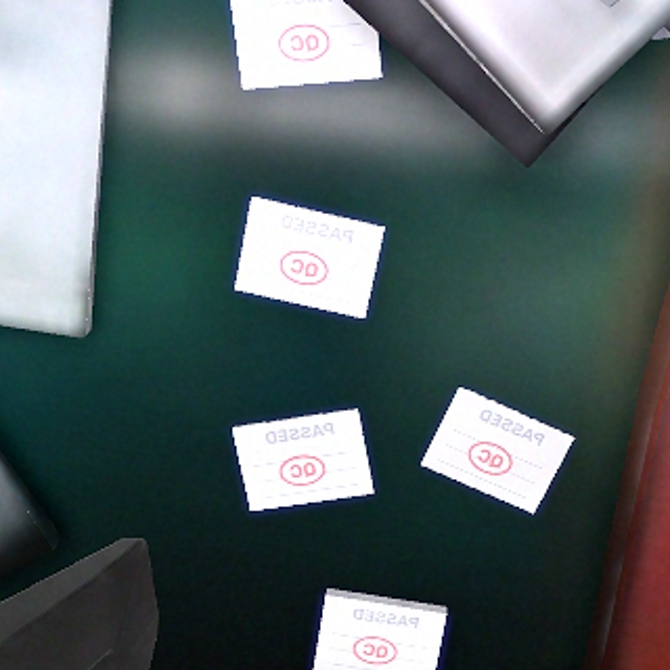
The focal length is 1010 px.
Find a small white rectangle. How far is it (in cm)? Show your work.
Location: (520, 463)
Endpoints: (439, 424), (552, 475)
Span in pixels = √((552 - 439)² + (475 - 424)²) = 124 px
Actual span ≈ 4.6 cm
Depth = focal length × actual span / span in pixels = 1010 × 4.6 / 124 = 37.5 cm
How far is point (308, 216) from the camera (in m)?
0.343
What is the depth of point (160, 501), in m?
0.373
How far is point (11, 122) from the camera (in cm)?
33.0
